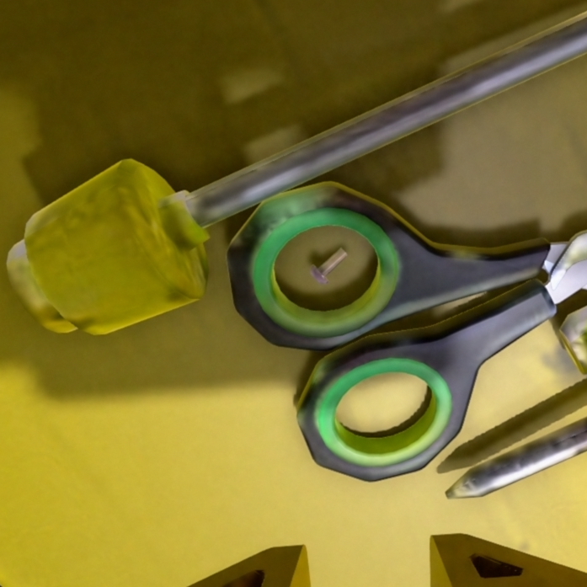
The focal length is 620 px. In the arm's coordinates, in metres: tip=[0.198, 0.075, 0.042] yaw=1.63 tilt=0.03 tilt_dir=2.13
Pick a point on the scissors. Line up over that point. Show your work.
Scissors: pixel (425, 350)
Spot straight below the gripper: (355, 383)
Offset right in the picture ≈ 0.015 m
Offset up in the picture ≈ 0.007 m
Picture right, in the arm's axes = (cos(yaw), sin(yaw)) = (cos(1.63), sin(1.63)) = (-0.059, 0.998)
Picture up, in the arm's axes = (-sin(yaw), cos(yaw)) = (-0.998, -0.059)
Move = offset right × picture right + offset up × picture up = 0.015 × (-0.059, 0.998) + 0.007 × (-0.998, -0.059) = (-0.008, 0.015) m
Target = tip + move = (0.198, 0.075) + (-0.008, 0.015) = (0.190, 0.090) m
Length of the move = √((-0.008)² + 0.015²) = 0.017 m
Already lined up (within 0.02 m)? 0.017 < 0.02, so yes
